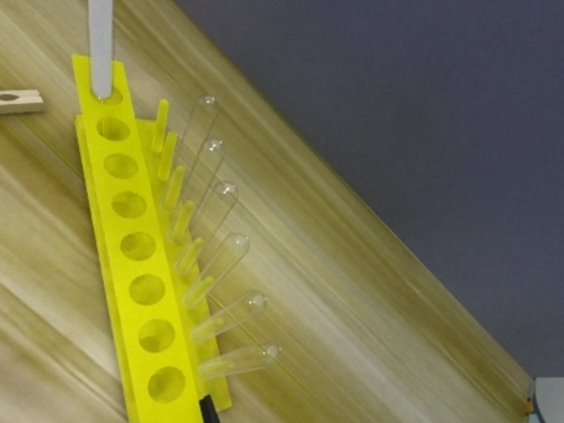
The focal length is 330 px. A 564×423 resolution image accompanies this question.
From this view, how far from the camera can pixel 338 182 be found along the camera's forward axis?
47.6 cm

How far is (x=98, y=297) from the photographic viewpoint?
0.968ft

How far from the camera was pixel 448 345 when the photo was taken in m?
0.425

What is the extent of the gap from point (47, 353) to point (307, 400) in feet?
0.753

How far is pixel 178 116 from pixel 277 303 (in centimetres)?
24.5

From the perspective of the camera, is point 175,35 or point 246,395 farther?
point 175,35

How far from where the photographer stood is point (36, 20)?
0.397 m

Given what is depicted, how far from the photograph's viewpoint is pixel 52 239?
30.4 centimetres

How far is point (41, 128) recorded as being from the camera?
0.346 meters

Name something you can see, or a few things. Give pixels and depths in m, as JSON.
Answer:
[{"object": "empty test tube", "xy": [217, 208], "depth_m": 0.207}]

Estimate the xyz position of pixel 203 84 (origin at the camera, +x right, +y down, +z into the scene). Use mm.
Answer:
(-92, -155, 452)

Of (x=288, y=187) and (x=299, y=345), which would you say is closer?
(x=299, y=345)

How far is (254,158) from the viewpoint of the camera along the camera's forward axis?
0.432 m

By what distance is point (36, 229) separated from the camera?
30.3 cm

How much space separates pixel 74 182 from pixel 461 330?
1.697 feet

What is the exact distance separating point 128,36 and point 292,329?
0.391 metres

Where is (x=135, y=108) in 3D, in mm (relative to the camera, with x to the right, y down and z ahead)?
(-153, -107, 396)

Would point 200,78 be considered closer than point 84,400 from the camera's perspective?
No
